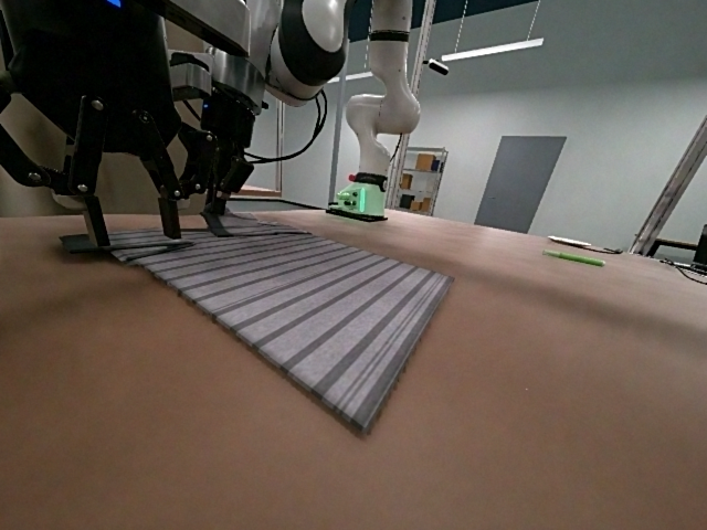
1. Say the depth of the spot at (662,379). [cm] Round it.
17 centimeters
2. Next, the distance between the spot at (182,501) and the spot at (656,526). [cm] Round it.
18 centimeters
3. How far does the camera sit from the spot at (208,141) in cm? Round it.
21 centimeters
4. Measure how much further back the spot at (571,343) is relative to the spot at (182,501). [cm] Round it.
13 centimeters
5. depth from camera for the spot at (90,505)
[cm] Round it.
7 centimeters
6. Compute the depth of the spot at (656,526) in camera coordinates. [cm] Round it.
9 centimeters
